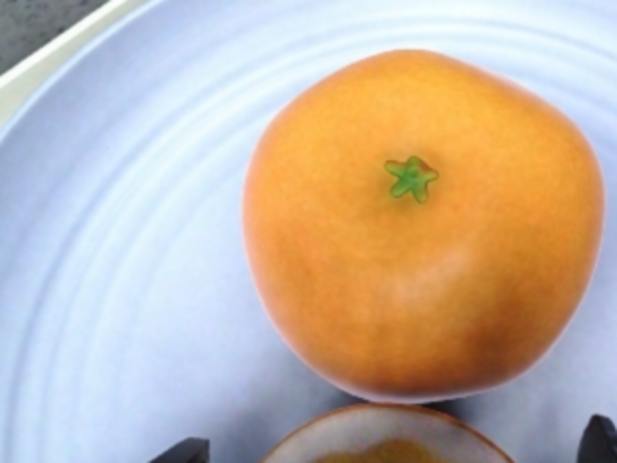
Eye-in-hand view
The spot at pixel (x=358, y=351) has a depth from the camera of 11.9 cm.
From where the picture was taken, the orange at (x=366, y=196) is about 11.8 cm away.
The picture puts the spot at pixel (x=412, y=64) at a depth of 12.8 cm.
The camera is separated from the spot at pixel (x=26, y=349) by 17.4 cm.
